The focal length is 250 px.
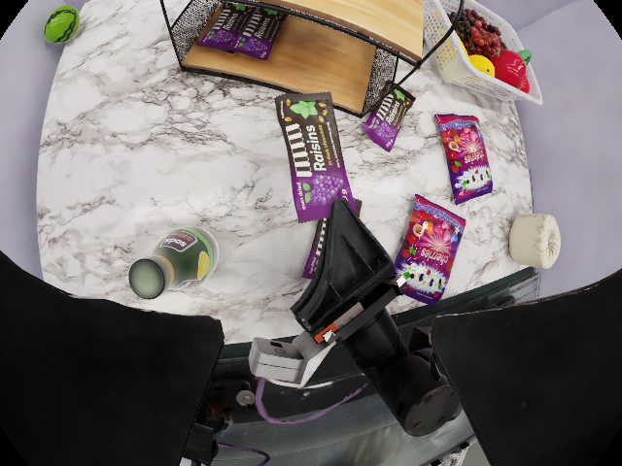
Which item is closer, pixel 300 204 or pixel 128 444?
pixel 128 444

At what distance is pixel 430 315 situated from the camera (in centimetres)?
43.6

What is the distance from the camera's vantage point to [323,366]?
1.203 ft

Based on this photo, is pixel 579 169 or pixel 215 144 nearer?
pixel 215 144

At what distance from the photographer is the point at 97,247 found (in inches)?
10.98

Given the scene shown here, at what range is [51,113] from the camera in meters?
0.235

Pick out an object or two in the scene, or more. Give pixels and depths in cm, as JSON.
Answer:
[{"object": "white plastic fruit basket", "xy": [457, 70], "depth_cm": 34.9}, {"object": "shelf", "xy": [300, 41], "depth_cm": 32.4}, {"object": "purple snack packet", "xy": [312, 178], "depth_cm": 23.5}, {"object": "green bottle", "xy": [198, 250], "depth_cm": 21.7}]

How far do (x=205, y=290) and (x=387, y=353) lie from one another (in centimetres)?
24.7

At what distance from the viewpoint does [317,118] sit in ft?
0.785

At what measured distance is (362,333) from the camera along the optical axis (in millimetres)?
215

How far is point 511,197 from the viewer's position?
477 mm

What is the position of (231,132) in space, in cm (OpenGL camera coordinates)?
(-11.1, 14.1, -32.4)

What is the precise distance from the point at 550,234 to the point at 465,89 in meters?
0.384

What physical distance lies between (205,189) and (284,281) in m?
0.168

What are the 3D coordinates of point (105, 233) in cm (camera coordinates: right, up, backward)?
(-29.9, -0.1, -28.2)

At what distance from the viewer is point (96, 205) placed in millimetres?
276

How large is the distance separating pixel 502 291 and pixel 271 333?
0.537 m

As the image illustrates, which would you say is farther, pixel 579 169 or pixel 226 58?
pixel 579 169
